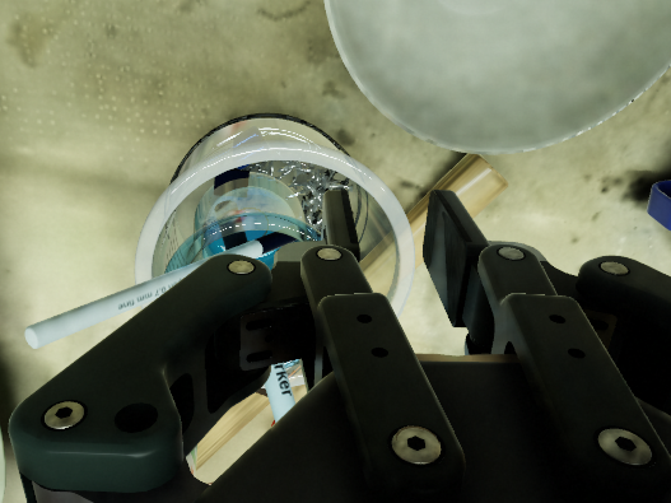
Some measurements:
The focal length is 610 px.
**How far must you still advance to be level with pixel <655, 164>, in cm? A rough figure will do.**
13

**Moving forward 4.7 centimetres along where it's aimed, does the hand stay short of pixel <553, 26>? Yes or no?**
yes

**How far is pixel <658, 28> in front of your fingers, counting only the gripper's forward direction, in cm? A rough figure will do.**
8

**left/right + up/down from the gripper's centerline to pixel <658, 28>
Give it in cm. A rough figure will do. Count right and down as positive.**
[11, -4]

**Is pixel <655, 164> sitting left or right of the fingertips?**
right

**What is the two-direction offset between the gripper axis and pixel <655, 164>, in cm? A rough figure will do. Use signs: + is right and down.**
[15, 3]

